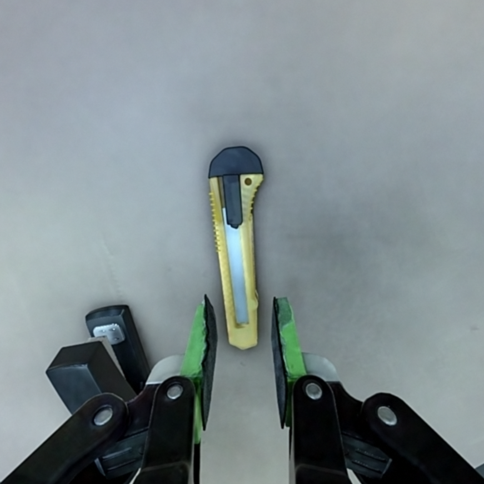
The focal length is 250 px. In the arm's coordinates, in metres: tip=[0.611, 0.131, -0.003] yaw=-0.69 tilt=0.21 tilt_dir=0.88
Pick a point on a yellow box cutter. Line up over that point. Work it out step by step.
Yellow box cutter: pixel (237, 268)
Going straight down, the gripper lands at: (244, 275)
Offset right in the picture ≈ -0.005 m
Offset up in the picture ≈ 0.005 m
Picture right, in the arm's axes = (cos(yaw), sin(yaw)) = (cos(-0.69), sin(-0.69)) = (0.771, -0.637)
Picture up, in the arm's axes = (-sin(yaw), cos(yaw)) = (0.637, 0.771)
Move = offset right × picture right + offset up × picture up = -0.005 × (0.771, -0.637) + 0.005 × (0.637, 0.771) = (-0.001, 0.007) m
New position = tip + move = (0.611, 0.131) + (-0.001, 0.007) = (0.610, 0.138) m
Distance to move = √((-0.001)² + 0.007²) = 0.007 m
Lined up to begin with (within 0.02 m)? 0.007 < 0.02, so yes
